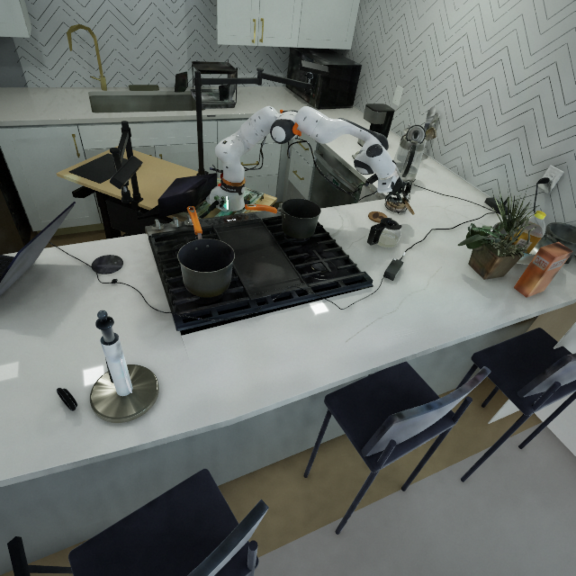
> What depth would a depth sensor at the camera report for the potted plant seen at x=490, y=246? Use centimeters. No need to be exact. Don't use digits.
One hundred sixty-three centimetres
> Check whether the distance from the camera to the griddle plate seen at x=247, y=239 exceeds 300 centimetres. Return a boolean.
False
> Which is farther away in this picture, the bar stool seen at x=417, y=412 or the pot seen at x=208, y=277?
The pot
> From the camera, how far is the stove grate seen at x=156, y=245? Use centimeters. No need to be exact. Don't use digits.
One hundred fifty-eight centimetres
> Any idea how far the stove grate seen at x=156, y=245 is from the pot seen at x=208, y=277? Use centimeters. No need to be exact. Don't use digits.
Forty-one centimetres
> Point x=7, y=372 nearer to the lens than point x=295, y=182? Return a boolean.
True
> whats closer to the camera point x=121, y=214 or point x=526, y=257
Point x=526, y=257
